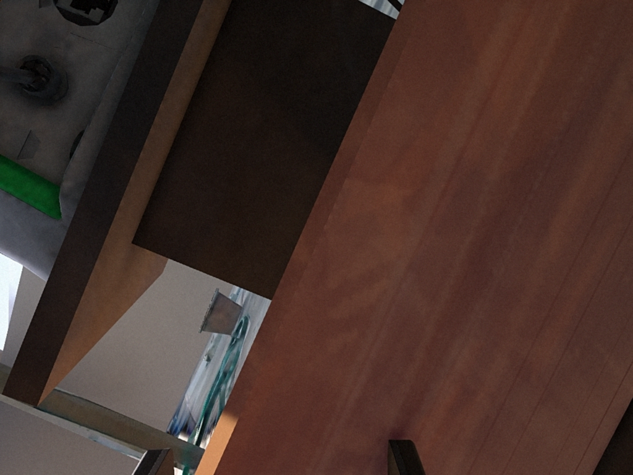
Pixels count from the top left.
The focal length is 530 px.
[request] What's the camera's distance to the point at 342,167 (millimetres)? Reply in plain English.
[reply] It's about 109mm away.
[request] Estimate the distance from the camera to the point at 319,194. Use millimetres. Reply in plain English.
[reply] The point at 319,194 sits about 112mm away.
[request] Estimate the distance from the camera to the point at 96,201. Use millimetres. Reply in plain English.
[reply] Depth: 172mm.
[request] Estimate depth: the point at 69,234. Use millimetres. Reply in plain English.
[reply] Approximately 173mm.
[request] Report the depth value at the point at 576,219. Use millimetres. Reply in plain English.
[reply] The depth is 165mm.
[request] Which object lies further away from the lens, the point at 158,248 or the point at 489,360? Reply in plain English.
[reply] That would be the point at 158,248.
